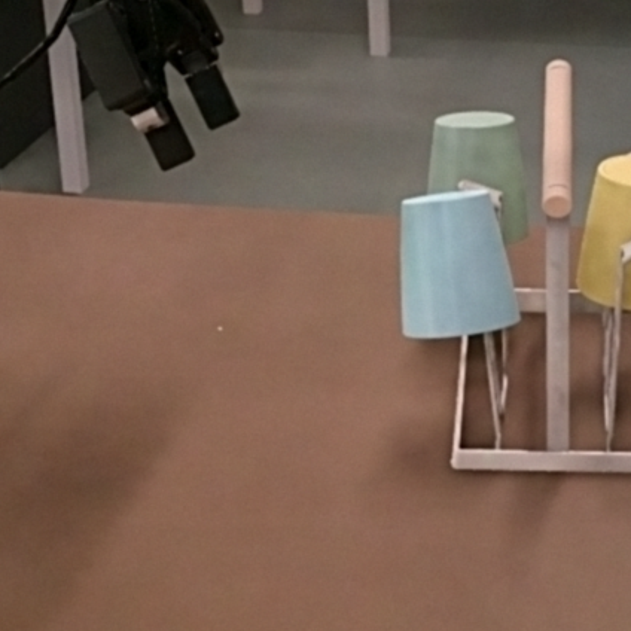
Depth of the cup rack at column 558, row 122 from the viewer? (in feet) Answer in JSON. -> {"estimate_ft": 3.7}
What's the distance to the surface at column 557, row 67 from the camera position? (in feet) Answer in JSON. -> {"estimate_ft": 4.0}
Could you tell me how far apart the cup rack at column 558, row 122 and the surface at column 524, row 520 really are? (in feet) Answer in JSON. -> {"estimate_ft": 0.8}
